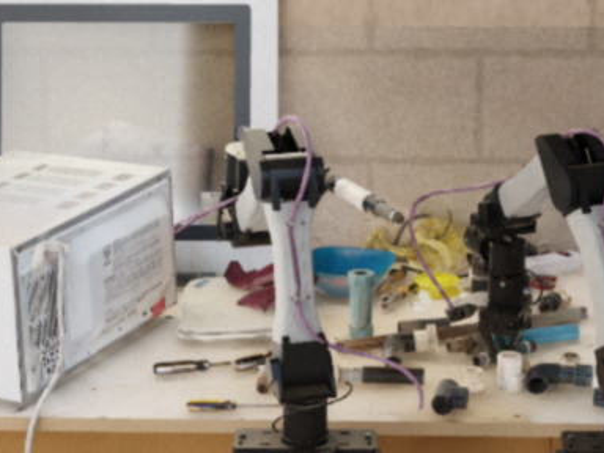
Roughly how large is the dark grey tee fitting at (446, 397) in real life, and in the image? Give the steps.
Real span ≈ 5.3 cm
Endpoints: (434, 397), (468, 397)
Span in pixels = 468 - 434 = 34 px
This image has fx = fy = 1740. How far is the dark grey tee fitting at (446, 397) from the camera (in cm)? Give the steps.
Distance = focal length * real span / span in pixels = 1740 * 5.3 / 34 = 271.2 cm
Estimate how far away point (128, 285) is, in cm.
281.2
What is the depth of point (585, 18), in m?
3.23
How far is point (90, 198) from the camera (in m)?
2.79
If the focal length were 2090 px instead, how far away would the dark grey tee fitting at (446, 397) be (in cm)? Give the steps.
Distance = focal length * real span / span in pixels = 2090 * 5.3 / 34 = 325.8 cm
